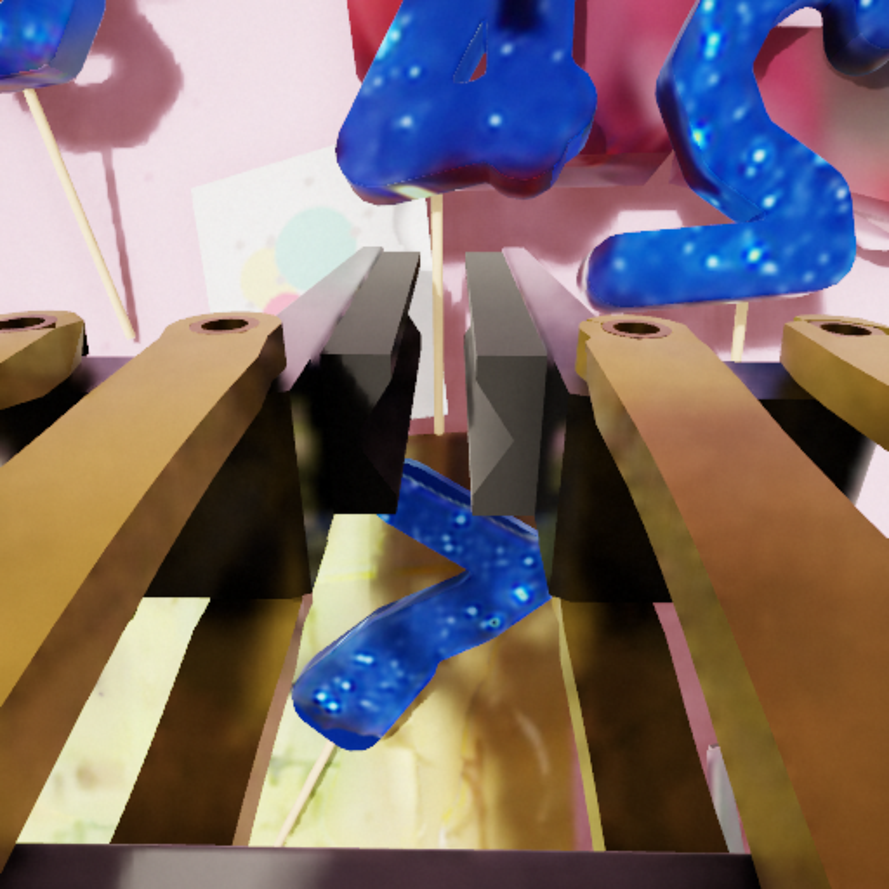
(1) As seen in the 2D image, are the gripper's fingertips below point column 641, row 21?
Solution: Yes.
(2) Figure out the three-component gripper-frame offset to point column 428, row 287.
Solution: Move 3 mm to the left, 2 mm up and 8 mm forward.
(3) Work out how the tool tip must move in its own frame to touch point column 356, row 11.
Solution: Move the gripper 16 mm to the left, 51 mm up and 10 mm forward.
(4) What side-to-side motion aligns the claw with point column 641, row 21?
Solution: Estimate: 36 mm to the right.
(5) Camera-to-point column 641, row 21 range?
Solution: I'd say 113 mm.
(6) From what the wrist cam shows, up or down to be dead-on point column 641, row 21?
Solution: Up.
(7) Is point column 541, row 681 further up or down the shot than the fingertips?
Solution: In the shot, point column 541, row 681 appears further down.
